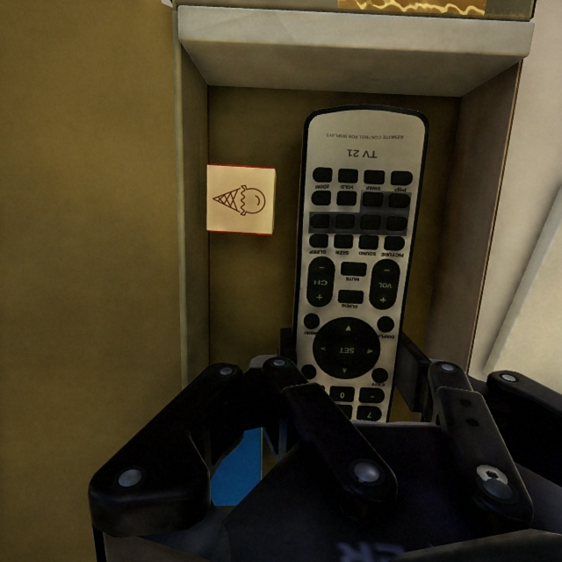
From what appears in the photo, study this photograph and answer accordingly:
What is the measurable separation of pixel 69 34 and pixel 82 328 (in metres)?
0.085

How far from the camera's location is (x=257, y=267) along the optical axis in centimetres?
17.2

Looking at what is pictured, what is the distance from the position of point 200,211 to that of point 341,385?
0.342 feet

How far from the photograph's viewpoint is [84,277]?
0.105 m

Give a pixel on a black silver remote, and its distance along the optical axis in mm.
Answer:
(372, 162), 131 mm

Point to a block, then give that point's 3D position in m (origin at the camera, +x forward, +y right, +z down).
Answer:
[252, 213], at (0.137, -0.012, -0.028)

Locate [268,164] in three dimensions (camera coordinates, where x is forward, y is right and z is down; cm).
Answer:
(16.0, -0.6, -5.6)

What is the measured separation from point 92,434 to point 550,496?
0.131 metres

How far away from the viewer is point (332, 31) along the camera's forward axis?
108 mm

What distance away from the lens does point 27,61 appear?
8.6 cm

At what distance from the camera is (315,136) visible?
129 mm

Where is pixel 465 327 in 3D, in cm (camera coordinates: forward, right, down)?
(14.1, 7.9, 2.0)

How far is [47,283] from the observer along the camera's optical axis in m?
0.098

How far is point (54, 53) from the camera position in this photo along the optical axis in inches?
3.55

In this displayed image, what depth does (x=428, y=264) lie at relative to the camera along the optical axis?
0.171m

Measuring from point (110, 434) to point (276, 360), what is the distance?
2.59 inches

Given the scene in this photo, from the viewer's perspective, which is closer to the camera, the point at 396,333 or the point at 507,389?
the point at 507,389

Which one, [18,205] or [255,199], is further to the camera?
[255,199]

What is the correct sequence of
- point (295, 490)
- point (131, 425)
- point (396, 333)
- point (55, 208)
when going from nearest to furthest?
point (295, 490), point (55, 208), point (131, 425), point (396, 333)
